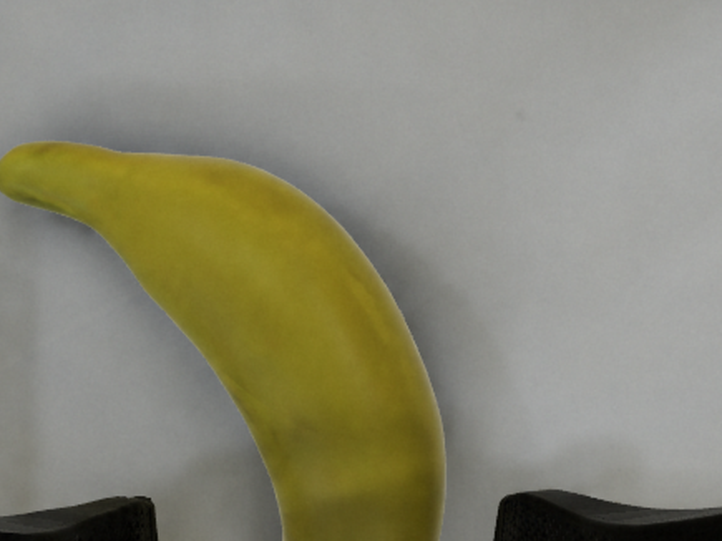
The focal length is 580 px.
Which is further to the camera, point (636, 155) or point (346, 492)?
point (636, 155)

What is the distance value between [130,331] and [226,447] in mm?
35

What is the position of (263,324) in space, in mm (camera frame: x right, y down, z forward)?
(-15, 8, 86)

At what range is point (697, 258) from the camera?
0.126 meters

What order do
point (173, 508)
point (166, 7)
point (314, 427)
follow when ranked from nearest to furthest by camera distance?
point (314, 427)
point (166, 7)
point (173, 508)

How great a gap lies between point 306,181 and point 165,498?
3.34 inches

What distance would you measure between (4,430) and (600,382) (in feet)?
0.495

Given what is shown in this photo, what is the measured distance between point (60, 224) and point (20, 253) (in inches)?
0.51

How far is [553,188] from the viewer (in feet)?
0.398

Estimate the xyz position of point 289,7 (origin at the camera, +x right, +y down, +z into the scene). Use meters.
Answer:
(-0.014, -0.055, 0.111)

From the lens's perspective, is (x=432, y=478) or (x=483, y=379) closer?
(x=432, y=478)

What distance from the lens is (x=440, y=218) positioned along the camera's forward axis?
4.77 inches

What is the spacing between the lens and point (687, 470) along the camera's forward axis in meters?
0.137

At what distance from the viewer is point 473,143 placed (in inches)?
4.67

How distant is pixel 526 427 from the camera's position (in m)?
0.131

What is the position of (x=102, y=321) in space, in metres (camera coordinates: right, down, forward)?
(-0.059, 0.011, 0.121)

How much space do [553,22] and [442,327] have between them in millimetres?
73

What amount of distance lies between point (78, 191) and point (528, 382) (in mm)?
105

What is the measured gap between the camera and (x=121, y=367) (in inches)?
4.85

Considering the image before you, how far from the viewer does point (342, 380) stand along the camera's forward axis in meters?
0.086

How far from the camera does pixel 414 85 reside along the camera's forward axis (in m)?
0.116

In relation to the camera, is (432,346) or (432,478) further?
(432,346)

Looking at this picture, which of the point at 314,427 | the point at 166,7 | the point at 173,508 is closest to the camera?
the point at 314,427
